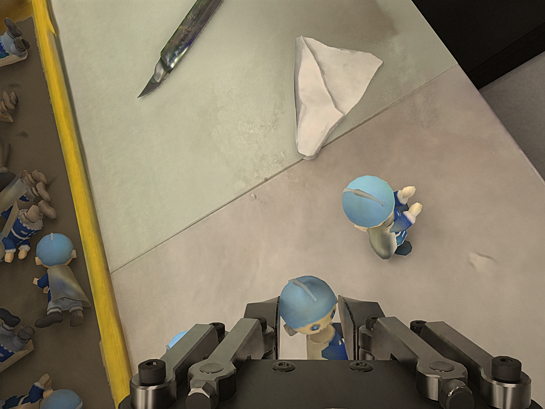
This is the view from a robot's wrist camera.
### Report the depth value at the figurine @ (57, 288). Reply in plain English.
The distance from the camera to the figurine @ (57, 288) comes out to 0.340 m.

### Please compare the white tissue @ (346, 83) and the utility knife @ (178, 39) and say which is nearer to the camera. Reply in plain English.
Looking at the white tissue @ (346, 83) and the utility knife @ (178, 39), what sits nearer the lens is the white tissue.

### what is distance of pixel (207, 336) to the camera
Reply in plain English.
From where the picture was taken, pixel (207, 336) is about 0.148 m away.

